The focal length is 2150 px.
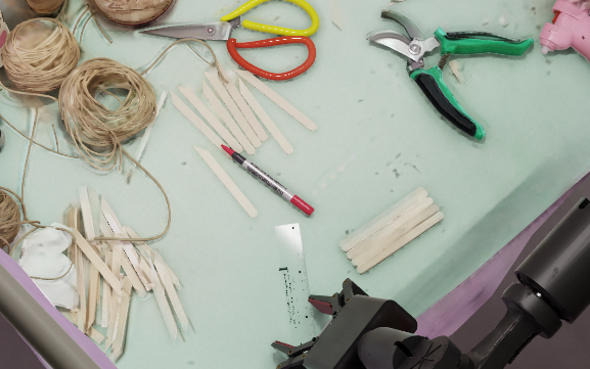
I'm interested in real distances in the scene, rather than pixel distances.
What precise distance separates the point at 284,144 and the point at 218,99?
0.297 feet

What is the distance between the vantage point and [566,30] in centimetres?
236.9

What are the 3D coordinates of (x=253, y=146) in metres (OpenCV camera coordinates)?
(-0.046, -0.042, 2.368)

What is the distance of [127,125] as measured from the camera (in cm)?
235.9

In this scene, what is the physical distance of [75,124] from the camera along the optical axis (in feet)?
7.707

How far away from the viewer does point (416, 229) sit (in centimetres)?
233.8

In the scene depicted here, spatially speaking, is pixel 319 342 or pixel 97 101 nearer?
pixel 319 342

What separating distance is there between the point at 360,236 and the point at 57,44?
39.2 centimetres

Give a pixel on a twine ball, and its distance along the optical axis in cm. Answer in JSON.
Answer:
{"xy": [32, 68], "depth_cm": 233.5}

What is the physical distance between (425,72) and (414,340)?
0.470 meters

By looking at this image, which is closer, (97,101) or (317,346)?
(317,346)

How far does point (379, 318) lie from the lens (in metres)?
2.089

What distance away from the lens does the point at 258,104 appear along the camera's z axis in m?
2.381

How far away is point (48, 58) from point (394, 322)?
51.7 cm

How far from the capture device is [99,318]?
2323mm

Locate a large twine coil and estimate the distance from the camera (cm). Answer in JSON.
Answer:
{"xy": [100, 124], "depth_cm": 235.2}

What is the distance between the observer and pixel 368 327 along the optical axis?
6.841 feet

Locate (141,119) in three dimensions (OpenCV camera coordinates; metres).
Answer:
(-0.169, -0.072, 2.365)

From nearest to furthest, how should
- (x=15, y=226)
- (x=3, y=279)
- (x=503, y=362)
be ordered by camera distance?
1. (x=3, y=279)
2. (x=503, y=362)
3. (x=15, y=226)

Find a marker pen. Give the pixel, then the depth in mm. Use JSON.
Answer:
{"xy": [282, 191], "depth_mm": 2346}
